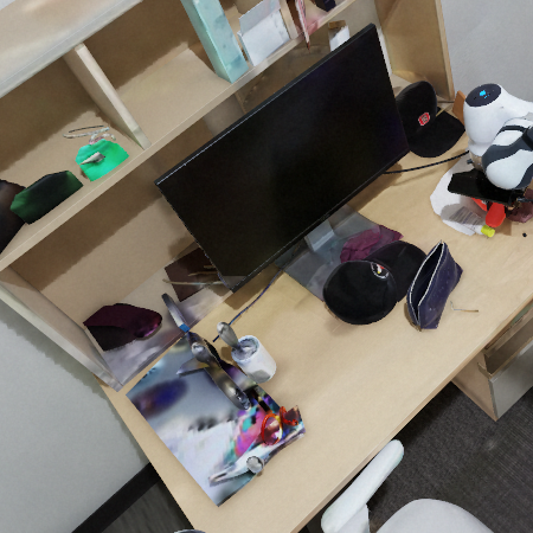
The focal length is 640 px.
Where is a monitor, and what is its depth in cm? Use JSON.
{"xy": [318, 156], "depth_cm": 135.2}
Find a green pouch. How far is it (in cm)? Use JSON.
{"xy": [92, 161], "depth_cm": 120.3}
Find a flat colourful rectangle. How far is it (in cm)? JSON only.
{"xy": [244, 428], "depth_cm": 137.5}
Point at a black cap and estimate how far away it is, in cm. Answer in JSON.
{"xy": [380, 284], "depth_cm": 144.3}
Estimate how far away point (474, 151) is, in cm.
130.2
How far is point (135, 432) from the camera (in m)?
1.459
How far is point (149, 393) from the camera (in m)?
1.482
